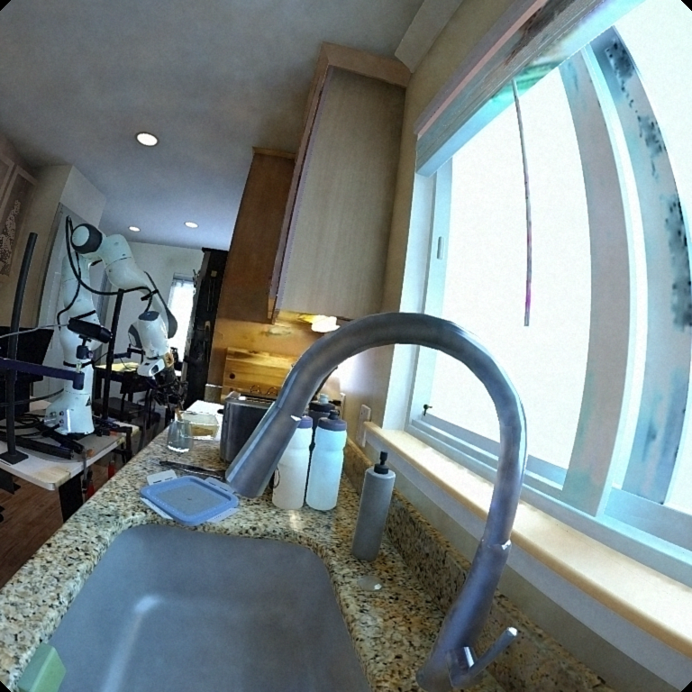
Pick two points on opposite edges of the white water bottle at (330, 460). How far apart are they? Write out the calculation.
Real size ≈ 7.0 cm
Edges: (311, 457), (342, 462)
Size in the image = √((342 - 311)² + (462 - 457)²) = 31 px
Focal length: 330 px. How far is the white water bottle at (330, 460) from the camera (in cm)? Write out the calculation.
Depth = focal length × real size / size in the image = 330 × 7.0 / 31 = 74.5 cm
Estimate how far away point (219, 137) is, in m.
1.60
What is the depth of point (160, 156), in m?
1.78
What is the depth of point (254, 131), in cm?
153.7
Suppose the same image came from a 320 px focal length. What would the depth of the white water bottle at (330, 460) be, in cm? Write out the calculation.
Depth = focal length × real size / size in the image = 320 × 7.0 / 31 = 72.3 cm
